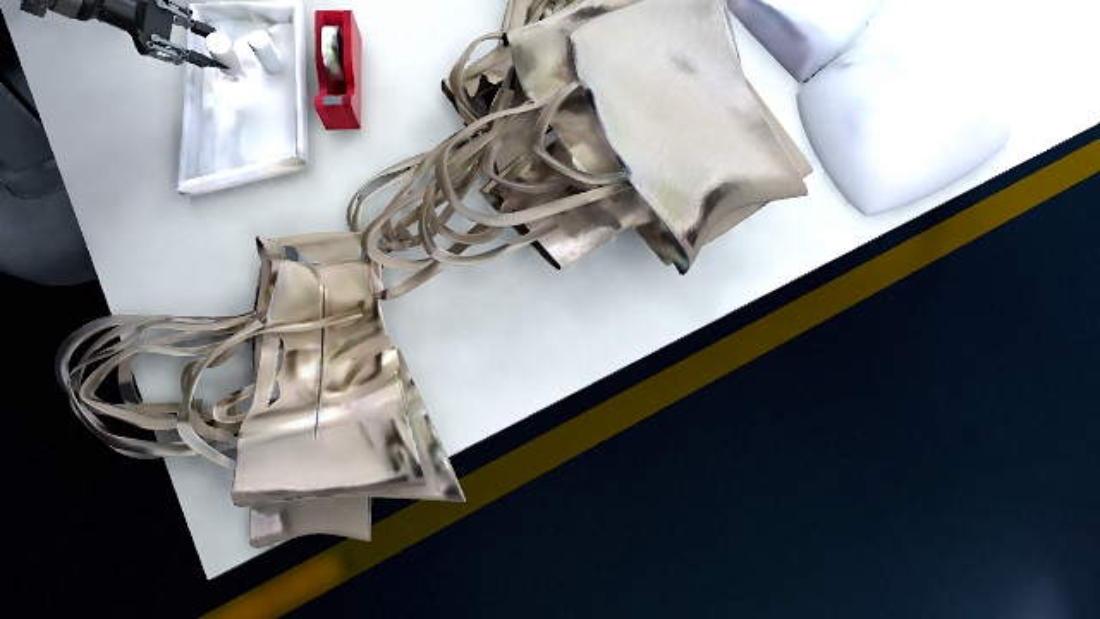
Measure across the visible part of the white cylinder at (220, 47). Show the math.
Physical span ≈ 7.3 cm
Endpoints: (212, 32), (235, 74)
Span in pixels = √((235 − 212)² + (74 − 32)²) = 48 px
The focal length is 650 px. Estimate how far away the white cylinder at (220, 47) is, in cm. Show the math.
Distance from the camera = focal length × physical span / span in pixels = 650 × 7.3 / 48 = 98.9 cm
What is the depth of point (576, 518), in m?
1.728
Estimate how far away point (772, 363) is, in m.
1.873
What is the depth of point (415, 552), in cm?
168.0
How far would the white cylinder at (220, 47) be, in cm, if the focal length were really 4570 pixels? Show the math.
Distance from the camera = focal length × physical span / span in pixels = 4570 × 7.3 / 48 = 695.0 cm
